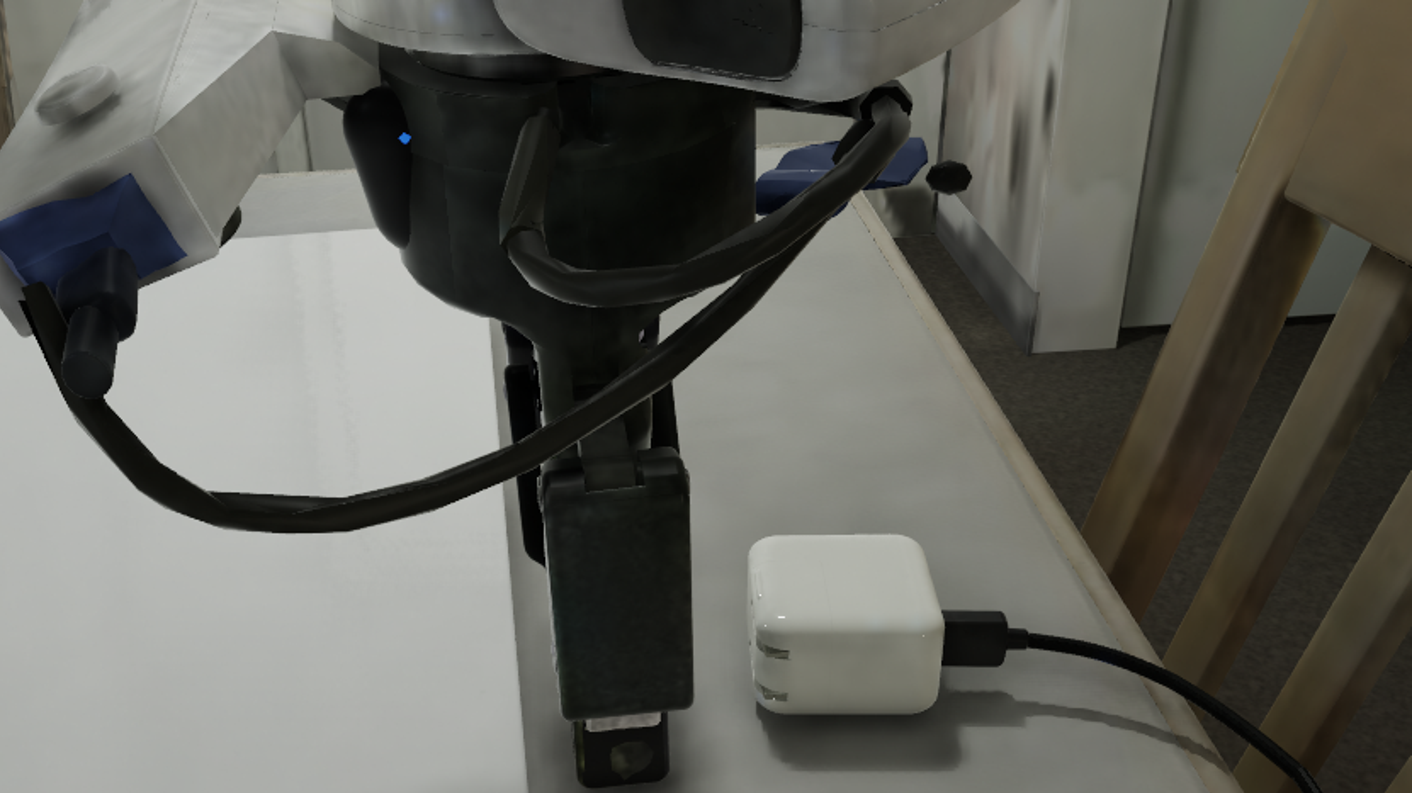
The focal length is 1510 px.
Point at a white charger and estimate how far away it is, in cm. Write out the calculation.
Pixel: (855, 617)
Edge pixels: (748, 624), (944, 624)
Span in the image = 944 − 748 = 196 px
Actual span ≈ 4.7 cm
Depth = focal length × actual span / span in the image = 1510 × 4.7 / 196 = 36.2 cm
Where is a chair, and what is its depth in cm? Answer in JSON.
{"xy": [1193, 389], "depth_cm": 57.5}
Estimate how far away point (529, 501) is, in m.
0.320
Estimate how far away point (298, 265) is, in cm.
63.2
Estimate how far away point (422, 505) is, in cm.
21.7
